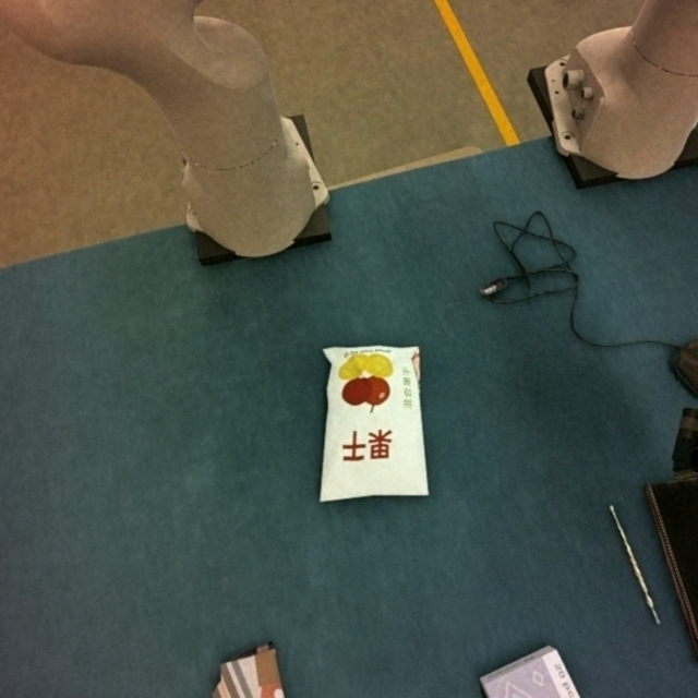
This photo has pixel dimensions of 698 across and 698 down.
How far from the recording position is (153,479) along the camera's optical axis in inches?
21.98

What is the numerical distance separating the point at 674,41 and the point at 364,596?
63.5 centimetres

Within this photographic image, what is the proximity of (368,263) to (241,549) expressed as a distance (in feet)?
1.197

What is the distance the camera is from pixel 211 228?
0.626 m

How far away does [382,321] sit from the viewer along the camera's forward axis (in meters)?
0.613

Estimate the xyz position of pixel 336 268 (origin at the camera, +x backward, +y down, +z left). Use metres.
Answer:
(-0.643, -0.102, 0.016)

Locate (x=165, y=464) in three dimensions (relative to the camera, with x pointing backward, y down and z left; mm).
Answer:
(-564, 128, 205)

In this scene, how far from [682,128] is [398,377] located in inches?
17.71

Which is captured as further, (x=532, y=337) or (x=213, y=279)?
(x=213, y=279)

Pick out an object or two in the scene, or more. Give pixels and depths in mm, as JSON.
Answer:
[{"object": "white snack packet", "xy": [378, 395], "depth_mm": 538}, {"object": "black cable", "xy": [501, 284], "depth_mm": 606}]

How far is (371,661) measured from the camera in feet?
1.589

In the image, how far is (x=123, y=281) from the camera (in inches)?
25.68

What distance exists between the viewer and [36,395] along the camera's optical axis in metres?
0.601

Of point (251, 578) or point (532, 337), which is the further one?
point (532, 337)

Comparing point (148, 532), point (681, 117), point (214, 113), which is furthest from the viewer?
point (681, 117)

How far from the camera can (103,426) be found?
0.583 meters

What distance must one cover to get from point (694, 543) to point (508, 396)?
224mm

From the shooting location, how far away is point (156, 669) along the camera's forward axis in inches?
19.34
